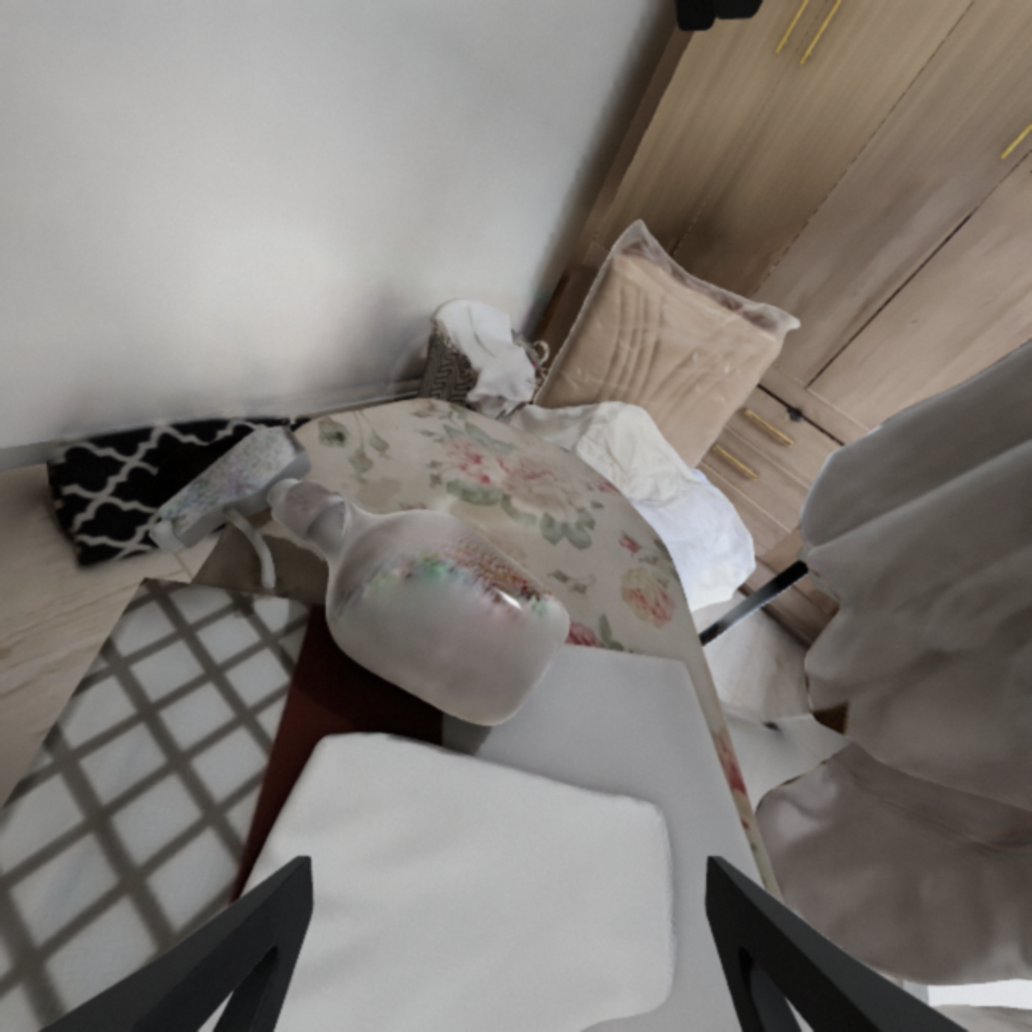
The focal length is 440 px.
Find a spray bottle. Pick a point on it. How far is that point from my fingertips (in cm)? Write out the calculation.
Where the fingertips would meet: pixel (509, 879), depth ≈ 10.0 cm
Spray bottle: pixel (468, 655), depth ≈ 20.2 cm
Ahead = object depth − fingertip depth = 20.2 − 10.0 = 10.2 cm
Right of the fingertips ≈ -2.0 cm
Down from the fingertips ≈ -1.9 cm
Total distance = √(ahead² + right² + down²) = √(10.2² + (-2.0)² + (-1.9)²) = 10.6 cm
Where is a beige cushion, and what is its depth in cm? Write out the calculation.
Location: (707, 360)
Edges: (582, 308), (738, 408)
Size in pixels = √((738 − 582)² + (408 − 308)²) = 185 px
Real size ≈ 44.1 cm
Depth = focal length × real size ÷ size in pixels = 440 × 44.1 ÷ 185 = 104.9 cm
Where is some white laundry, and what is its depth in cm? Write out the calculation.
Location: (479, 326)
Edges: (448, 300), (516, 406)
Size in pixels = √((516 − 448)² + (406 − 300)²) = 126 px
Real size ≈ 47.9 cm
Depth = focal length × real size ÷ size in pixels = 440 × 47.9 ÷ 126 = 167.3 cm
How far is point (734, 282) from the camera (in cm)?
162.6
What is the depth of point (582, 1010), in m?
0.182
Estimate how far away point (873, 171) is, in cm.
132.8
